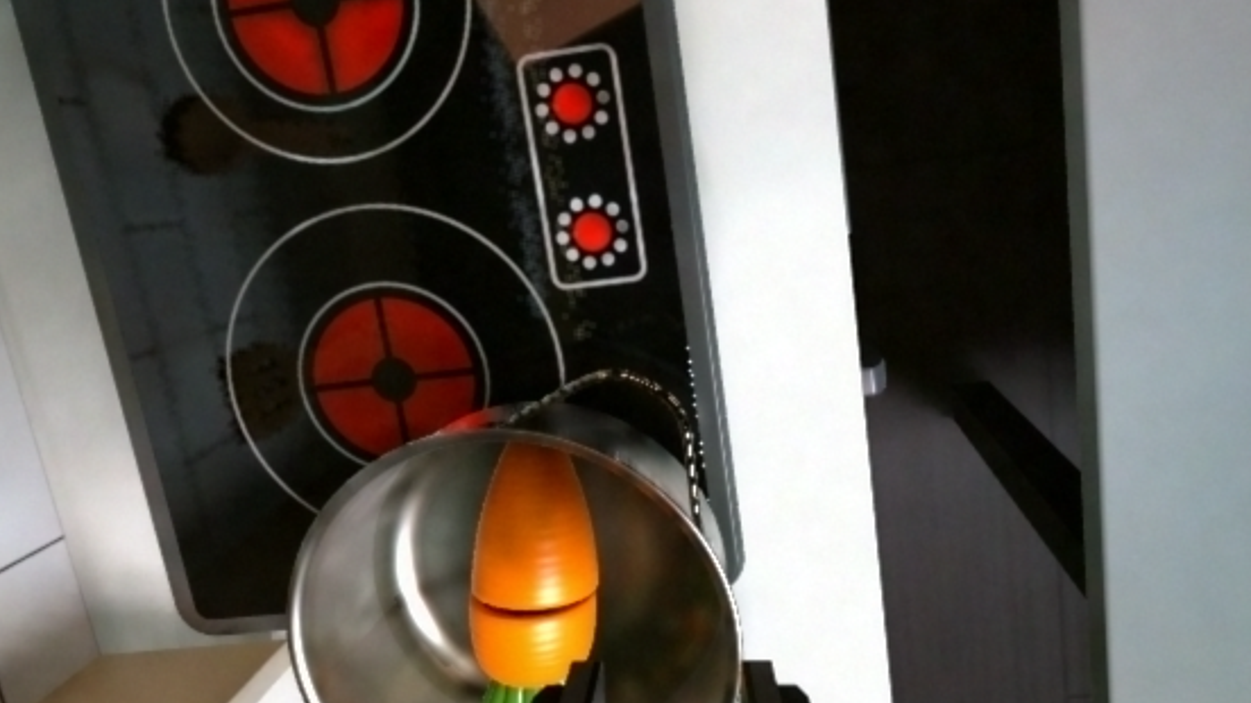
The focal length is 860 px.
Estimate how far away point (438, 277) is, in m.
0.26
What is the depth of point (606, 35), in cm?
24.0
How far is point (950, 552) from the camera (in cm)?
85.3
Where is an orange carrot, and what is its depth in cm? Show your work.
Location: (542, 545)
Endpoints: (478, 529), (591, 529)
Apparent span = 591 - 478 = 113 px
True span ≈ 3.2 cm
Distance from the camera = focal length × true span / apparent span = 860 × 3.2 / 113 = 24.4 cm
